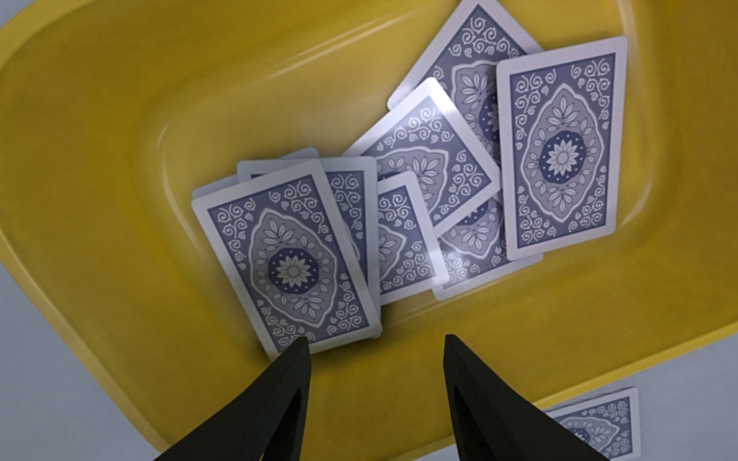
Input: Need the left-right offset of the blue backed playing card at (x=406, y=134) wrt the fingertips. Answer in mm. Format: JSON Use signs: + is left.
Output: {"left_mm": -12}
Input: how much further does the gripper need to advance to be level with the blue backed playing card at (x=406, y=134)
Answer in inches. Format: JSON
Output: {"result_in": 2.4}
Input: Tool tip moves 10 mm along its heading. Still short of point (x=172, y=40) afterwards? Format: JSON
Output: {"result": true}
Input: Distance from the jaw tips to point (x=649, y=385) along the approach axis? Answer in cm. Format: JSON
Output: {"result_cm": 5.8}
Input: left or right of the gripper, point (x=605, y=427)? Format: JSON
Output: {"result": "right"}
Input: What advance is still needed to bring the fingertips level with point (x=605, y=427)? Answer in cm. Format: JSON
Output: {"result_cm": 5.0}
